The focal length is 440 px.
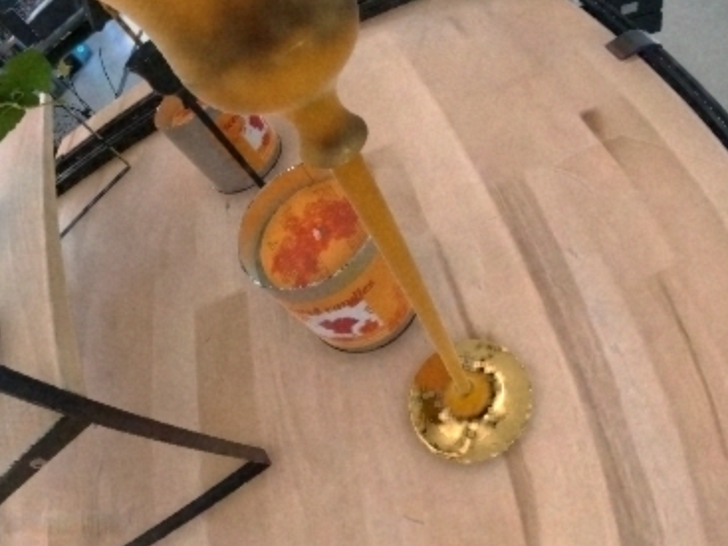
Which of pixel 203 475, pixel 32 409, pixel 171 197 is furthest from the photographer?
pixel 171 197

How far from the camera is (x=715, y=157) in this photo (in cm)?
23.4

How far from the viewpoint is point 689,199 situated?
23.0 centimetres

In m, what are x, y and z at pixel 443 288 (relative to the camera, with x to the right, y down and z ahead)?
(0.048, 0.010, 0.265)

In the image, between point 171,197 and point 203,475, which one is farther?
point 171,197

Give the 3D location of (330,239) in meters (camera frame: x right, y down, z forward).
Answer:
(-0.017, -0.017, 0.216)

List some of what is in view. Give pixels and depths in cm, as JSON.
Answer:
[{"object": "gold candle stick holder", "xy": [278, 8], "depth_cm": 3.5}, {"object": "orange candle", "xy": [356, 290], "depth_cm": 20.1}, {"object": "stand", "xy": [8, 392], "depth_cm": 9.9}]

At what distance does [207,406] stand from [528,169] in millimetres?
274

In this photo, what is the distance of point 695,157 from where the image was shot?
0.240m

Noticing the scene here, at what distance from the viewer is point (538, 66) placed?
0.322m

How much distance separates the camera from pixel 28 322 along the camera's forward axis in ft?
0.510

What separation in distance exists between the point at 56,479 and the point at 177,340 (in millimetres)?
183

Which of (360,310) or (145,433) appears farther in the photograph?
(360,310)

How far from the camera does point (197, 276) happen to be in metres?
0.339

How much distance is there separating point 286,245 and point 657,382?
0.214m

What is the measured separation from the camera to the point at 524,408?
8.32 inches

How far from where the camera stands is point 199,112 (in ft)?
0.771

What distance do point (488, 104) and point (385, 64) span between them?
4.72 inches
